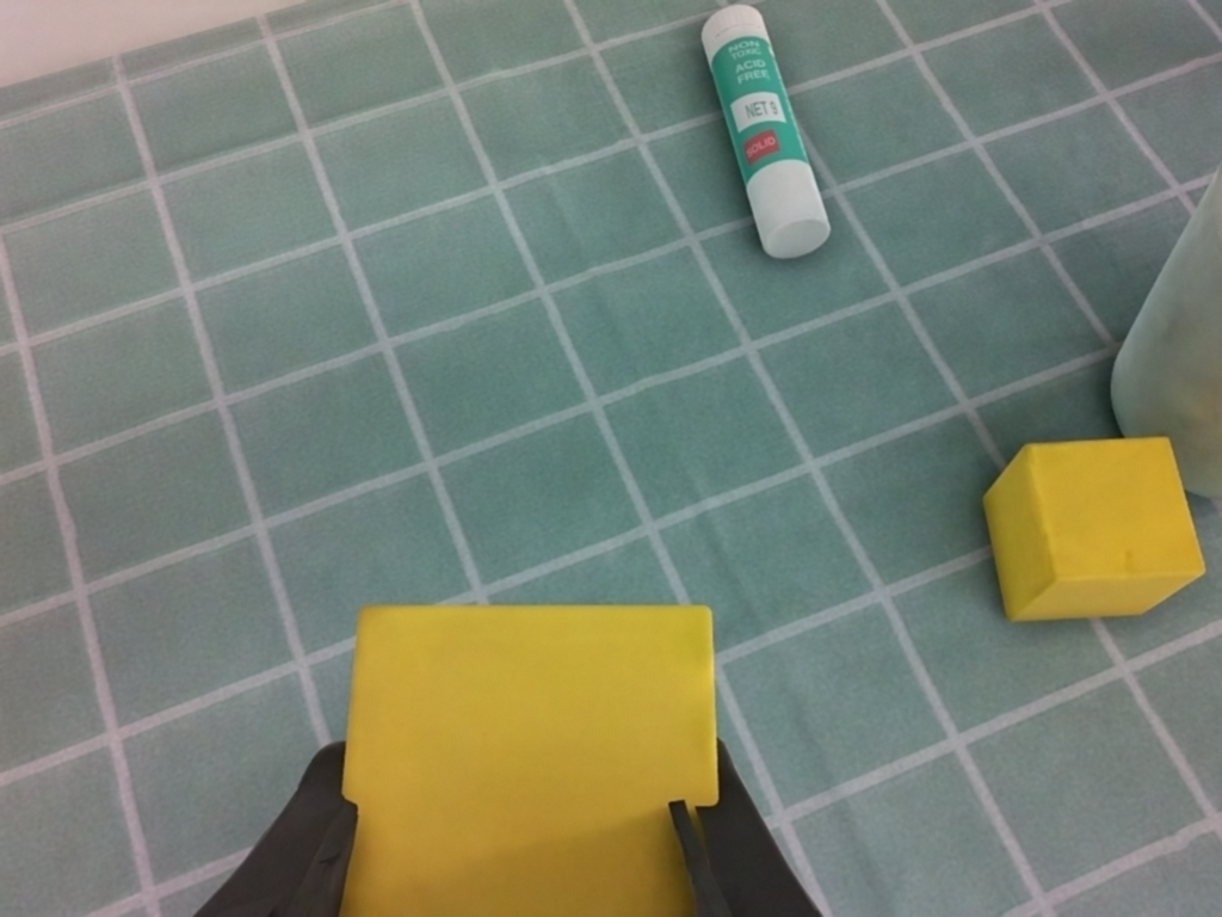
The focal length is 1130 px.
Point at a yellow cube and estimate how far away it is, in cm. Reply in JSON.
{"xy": [1054, 541], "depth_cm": 25.9}
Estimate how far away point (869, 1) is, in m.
0.371
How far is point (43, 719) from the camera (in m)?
0.278
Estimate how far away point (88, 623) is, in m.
0.288
